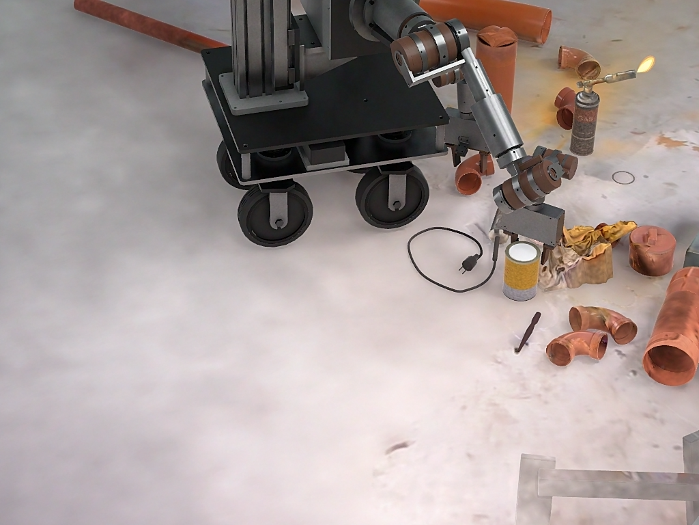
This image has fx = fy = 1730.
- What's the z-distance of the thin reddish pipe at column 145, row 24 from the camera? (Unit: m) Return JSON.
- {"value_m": 5.15}
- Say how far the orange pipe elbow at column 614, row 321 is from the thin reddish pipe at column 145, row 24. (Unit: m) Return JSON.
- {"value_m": 1.83}
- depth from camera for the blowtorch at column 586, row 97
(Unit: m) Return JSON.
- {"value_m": 4.63}
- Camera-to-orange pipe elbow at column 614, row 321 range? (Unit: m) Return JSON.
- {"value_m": 4.10}
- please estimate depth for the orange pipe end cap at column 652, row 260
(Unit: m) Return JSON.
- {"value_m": 4.29}
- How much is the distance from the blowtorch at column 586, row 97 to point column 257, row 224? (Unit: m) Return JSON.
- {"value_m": 0.98}
